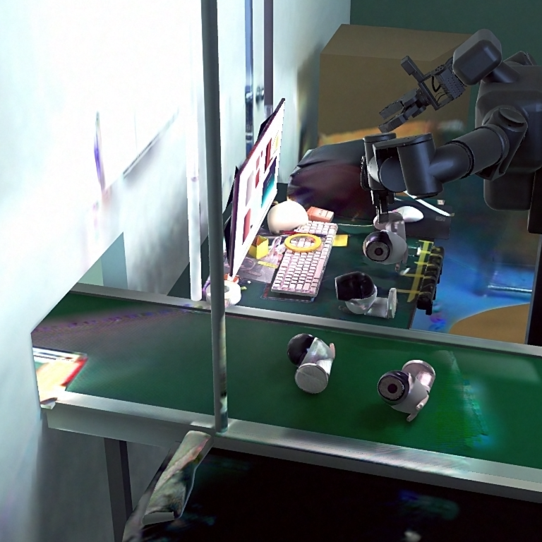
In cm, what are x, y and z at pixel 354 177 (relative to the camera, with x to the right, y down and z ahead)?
(25.2, -28.2, 314.3)

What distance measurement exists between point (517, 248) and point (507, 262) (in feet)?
0.269

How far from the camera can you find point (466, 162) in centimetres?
217.3

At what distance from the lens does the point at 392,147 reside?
216.6 cm

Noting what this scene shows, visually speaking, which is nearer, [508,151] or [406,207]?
[508,151]

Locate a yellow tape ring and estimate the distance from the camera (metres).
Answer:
(313, 238), 3.037 metres

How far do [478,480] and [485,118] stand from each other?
33.05 inches

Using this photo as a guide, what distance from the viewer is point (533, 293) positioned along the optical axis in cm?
278.3

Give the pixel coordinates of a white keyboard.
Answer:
(293, 271)

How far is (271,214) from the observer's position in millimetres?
3149

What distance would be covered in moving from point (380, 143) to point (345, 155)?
39.69 inches

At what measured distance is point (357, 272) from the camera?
270.0 cm

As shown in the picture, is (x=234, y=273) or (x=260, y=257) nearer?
(x=234, y=273)

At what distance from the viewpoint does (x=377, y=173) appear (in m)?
2.278

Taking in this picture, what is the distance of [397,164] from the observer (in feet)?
7.291

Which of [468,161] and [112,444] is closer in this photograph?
[468,161]

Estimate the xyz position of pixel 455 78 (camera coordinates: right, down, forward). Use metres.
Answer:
(0.520, -0.542, 2.939)

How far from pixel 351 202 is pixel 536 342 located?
2.401 feet

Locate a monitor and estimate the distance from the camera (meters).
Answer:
(246, 183), 2.715 meters

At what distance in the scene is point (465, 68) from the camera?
2479 mm
